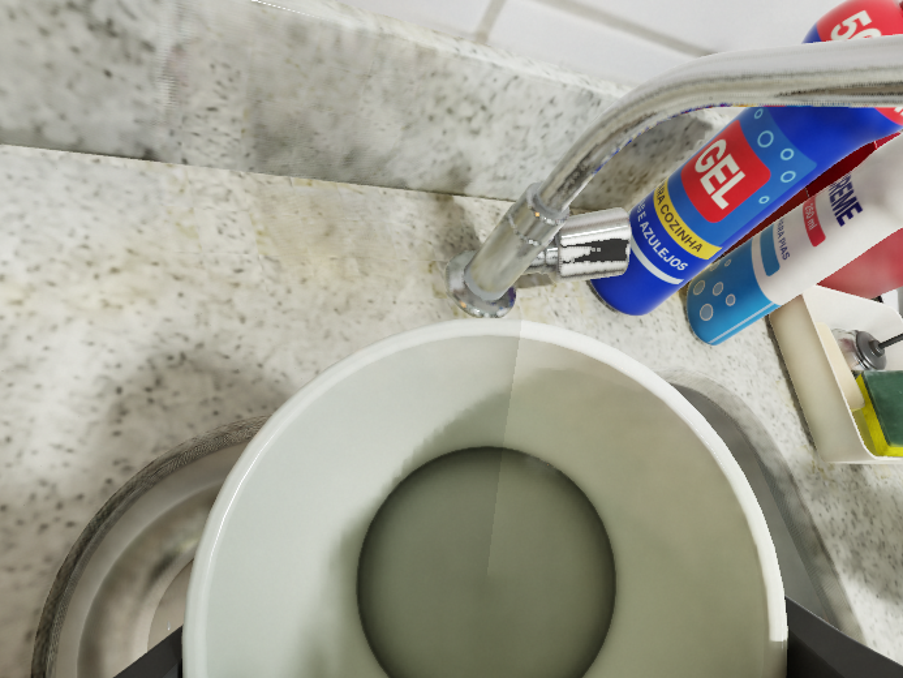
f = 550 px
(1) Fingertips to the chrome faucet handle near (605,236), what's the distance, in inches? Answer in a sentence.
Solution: Right now, the chrome faucet handle near (605,236) is 9.6 in from the gripper tips.
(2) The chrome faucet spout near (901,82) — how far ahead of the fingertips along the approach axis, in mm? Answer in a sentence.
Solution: Projected onto the approach axis, the distance from the fingertips to the chrome faucet spout near (901,82) comes to 72 mm.
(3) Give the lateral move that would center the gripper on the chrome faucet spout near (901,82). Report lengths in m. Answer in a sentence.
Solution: The left-right offset of the chrome faucet spout near (901,82) with respect to the end effector is 0.106 m to the right.
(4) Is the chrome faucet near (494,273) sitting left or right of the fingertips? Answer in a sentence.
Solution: Relative to the gripper, the chrome faucet near (494,273) is on the right.
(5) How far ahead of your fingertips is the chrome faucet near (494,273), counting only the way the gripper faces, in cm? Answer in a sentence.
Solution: Only counting the approach direction, the chrome faucet near (494,273) is forward of the fingertip plane by 22.4 cm.
